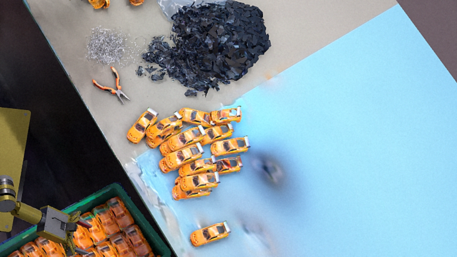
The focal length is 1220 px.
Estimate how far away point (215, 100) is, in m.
4.33
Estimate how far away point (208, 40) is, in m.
4.37
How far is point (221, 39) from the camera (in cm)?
437.2
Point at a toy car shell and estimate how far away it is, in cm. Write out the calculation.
Location: (124, 220)
Endpoints: (111, 198), (128, 227)
Apparent size = sqrt((128 - 111)^2 + (227 - 198)^2) = 34 px
Physical size ≈ 12.4 cm
Depth = focal length * physical size / apparent size = 1220 * 12.4 / 34 = 444.9 cm
